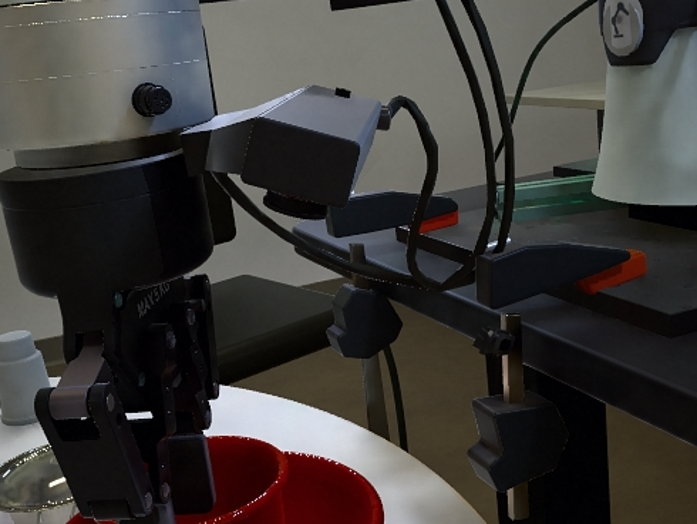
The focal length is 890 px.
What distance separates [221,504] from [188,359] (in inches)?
4.82

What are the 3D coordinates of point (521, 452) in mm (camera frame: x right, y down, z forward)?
(91, 100, 465)

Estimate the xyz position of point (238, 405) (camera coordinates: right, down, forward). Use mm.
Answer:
(-89, 115, 713)

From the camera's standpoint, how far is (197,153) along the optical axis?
0.305 meters

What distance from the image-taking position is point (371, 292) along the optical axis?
25.36 inches

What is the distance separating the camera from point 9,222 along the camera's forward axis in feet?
1.046

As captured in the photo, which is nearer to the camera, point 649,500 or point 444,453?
point 649,500

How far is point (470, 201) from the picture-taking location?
2.707ft

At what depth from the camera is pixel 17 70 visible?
0.947 ft

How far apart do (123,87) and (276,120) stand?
5.8cm

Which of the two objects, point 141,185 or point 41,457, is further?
point 41,457

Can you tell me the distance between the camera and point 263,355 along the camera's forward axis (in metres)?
1.570

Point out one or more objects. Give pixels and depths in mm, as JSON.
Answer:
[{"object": "cords", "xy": [518, 96], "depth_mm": 682}, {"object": "grey stepped cylinder", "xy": [14, 349], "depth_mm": 715}]

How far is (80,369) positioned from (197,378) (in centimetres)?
7.7

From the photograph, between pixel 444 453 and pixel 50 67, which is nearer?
pixel 50 67

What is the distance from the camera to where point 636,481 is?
189.7 cm

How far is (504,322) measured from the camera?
45.9 centimetres

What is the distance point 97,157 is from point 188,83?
0.041 metres
